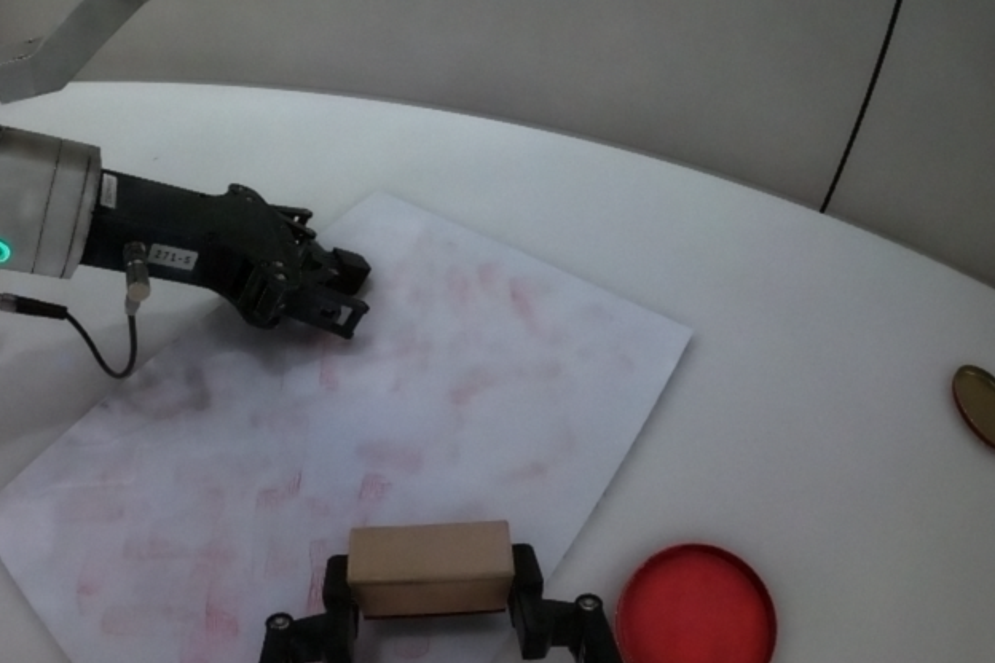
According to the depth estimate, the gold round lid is 0.254m from the camera.
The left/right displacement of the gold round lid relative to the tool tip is 0.344m to the right.
